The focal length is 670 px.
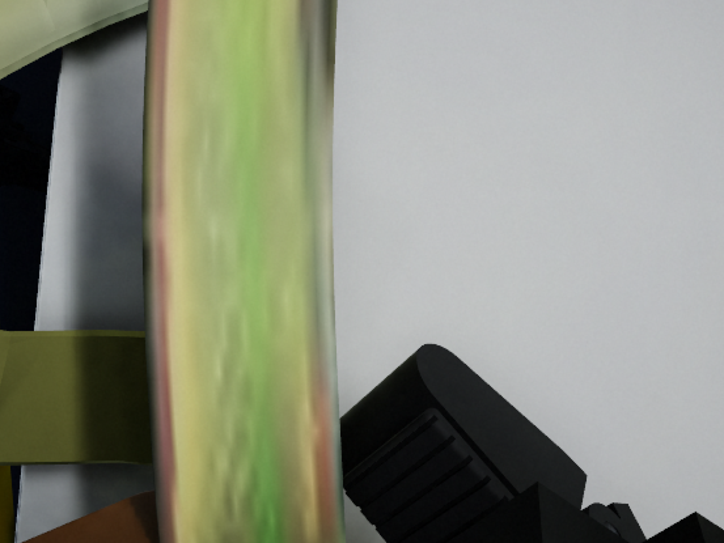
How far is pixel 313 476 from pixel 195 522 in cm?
2.1

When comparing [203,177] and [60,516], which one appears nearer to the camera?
[203,177]

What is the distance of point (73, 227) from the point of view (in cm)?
15.6

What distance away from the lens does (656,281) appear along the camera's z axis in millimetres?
146

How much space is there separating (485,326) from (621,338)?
0.096ft

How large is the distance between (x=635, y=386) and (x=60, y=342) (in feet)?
0.420

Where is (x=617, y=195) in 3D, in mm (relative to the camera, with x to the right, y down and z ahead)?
(55, -16, 146)

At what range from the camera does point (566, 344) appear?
0.487ft

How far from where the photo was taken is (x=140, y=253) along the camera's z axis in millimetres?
155

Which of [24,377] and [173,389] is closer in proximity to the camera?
[173,389]

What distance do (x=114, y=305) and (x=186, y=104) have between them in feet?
0.258

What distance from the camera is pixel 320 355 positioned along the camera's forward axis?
90 millimetres

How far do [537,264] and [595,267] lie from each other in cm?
1.2

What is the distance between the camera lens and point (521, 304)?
149 mm

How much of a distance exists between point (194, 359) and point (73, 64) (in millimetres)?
93

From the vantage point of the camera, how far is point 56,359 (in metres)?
0.151

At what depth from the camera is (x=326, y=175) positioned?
8.6 centimetres

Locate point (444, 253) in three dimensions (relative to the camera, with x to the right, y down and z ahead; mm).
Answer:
(18, -4, 149)

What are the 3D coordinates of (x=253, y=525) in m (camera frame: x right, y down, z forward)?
(-0.016, 0.037, 0.098)

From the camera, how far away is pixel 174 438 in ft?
0.323

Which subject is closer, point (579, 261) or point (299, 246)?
point (299, 246)
